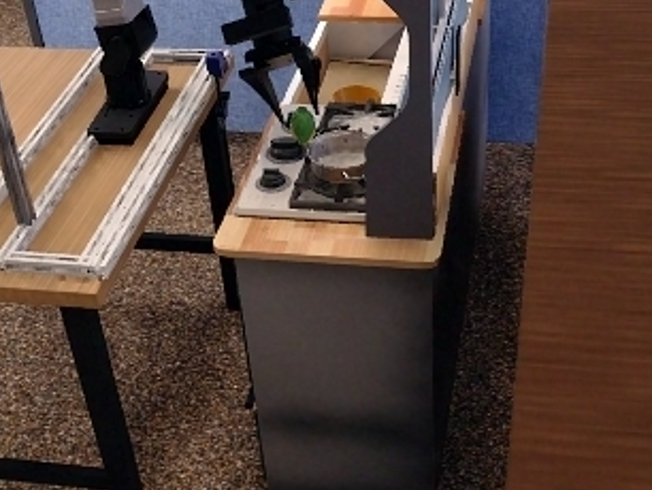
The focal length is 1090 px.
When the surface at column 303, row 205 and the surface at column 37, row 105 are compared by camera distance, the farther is the surface at column 37, row 105.
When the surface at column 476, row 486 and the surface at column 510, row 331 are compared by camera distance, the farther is the surface at column 510, row 331.
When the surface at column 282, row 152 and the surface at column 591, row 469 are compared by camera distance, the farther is the surface at column 282, row 152.
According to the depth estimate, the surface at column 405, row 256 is 1.37 meters from the camera.
